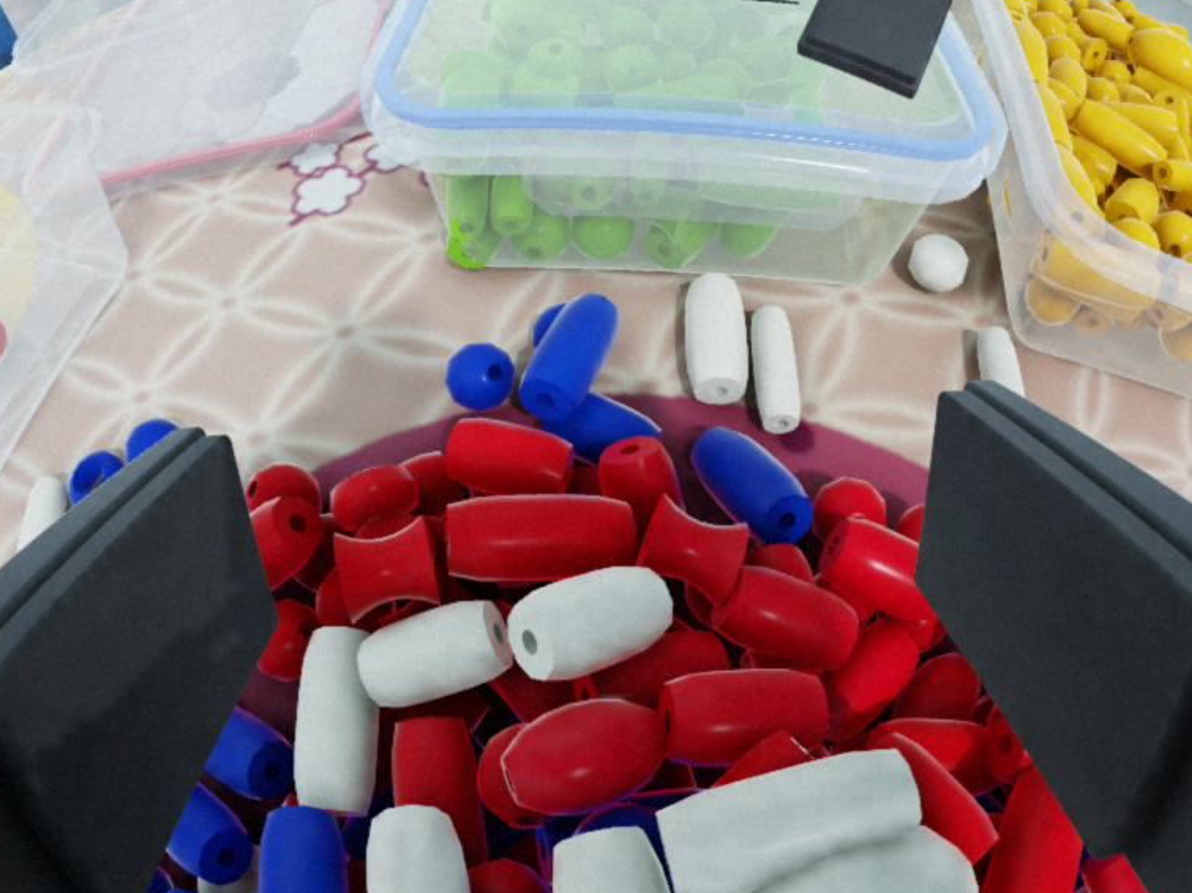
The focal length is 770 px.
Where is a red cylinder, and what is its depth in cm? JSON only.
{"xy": [625, 743], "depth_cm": 10.3}
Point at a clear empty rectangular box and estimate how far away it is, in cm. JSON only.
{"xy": [215, 21], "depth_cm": 15.6}
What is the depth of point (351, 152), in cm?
21.7
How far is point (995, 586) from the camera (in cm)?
6.2
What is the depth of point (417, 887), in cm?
8.9
